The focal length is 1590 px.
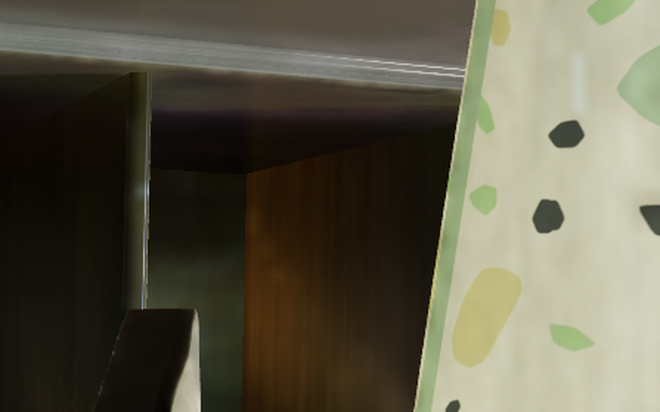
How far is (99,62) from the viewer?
40.2 centimetres

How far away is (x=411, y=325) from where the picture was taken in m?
0.526

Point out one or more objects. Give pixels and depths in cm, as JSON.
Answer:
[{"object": "white patterned coffee cup", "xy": [641, 247], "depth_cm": 24.1}]

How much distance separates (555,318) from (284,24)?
0.491 ft

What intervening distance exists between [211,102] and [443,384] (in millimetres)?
223

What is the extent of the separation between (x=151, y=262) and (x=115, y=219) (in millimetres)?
244

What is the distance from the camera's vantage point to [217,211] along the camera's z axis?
677mm

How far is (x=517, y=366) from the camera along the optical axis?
0.809 feet

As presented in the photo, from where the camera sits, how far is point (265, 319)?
65.2 centimetres

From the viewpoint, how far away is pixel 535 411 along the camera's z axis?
0.243 meters

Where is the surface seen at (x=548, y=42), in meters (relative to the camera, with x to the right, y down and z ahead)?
(0.035, -0.026, 0.255)

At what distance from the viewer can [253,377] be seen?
662 mm

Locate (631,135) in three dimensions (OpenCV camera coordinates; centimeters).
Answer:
(4.6, -1.1, 24.5)

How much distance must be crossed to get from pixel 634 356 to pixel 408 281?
0.960 ft

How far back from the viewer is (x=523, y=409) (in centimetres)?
24.4
